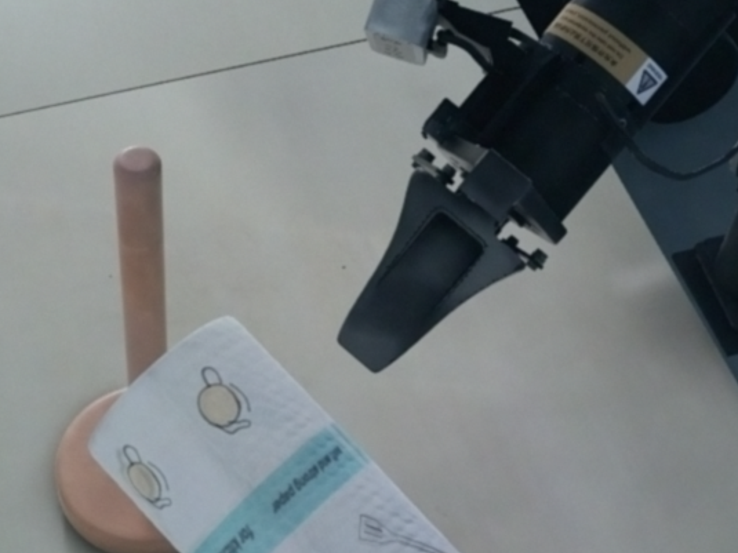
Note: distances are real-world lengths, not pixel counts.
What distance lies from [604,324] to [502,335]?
3.14 inches

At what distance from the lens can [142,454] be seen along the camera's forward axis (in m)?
0.59

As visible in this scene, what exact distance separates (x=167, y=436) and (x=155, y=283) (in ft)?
0.96

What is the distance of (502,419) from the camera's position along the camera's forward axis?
1.11 meters

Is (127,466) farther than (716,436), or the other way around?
(716,436)

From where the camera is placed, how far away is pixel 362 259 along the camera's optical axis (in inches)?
46.82

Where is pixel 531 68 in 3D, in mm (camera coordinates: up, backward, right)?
(84, -627, 66)

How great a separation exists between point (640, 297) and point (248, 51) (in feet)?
1.30

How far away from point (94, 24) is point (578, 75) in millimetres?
782

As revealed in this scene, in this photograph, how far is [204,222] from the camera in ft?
3.94

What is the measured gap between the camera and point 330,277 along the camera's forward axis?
1176 millimetres

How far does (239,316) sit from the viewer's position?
1147 millimetres

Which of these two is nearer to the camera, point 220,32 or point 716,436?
point 716,436

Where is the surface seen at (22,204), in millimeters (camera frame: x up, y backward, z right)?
(56, -1197, -268)

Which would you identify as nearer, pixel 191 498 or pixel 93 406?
pixel 191 498

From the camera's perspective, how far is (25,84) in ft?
4.18

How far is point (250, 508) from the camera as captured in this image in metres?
0.58
